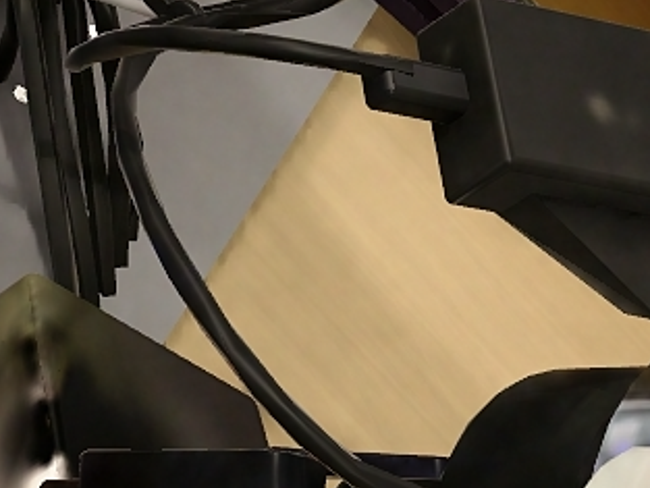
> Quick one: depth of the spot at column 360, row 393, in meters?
~1.26 m
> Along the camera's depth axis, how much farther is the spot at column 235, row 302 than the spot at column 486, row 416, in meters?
~0.26 m
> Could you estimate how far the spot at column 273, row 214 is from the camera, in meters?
~1.28 m
